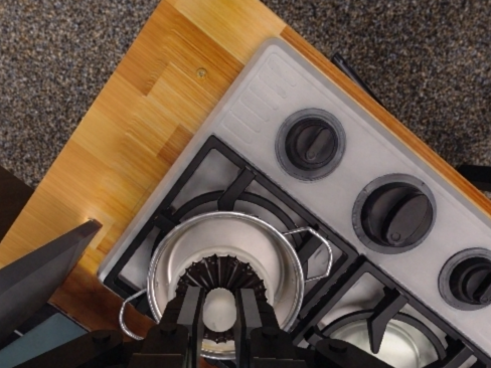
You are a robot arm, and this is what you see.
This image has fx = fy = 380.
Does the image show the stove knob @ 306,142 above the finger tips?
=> Yes.
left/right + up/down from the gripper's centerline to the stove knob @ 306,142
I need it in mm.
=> About 55 millimetres to the right and 70 millimetres up.
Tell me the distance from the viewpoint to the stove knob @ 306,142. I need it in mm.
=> Around 248 millimetres.
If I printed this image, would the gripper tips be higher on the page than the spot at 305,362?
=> Yes.
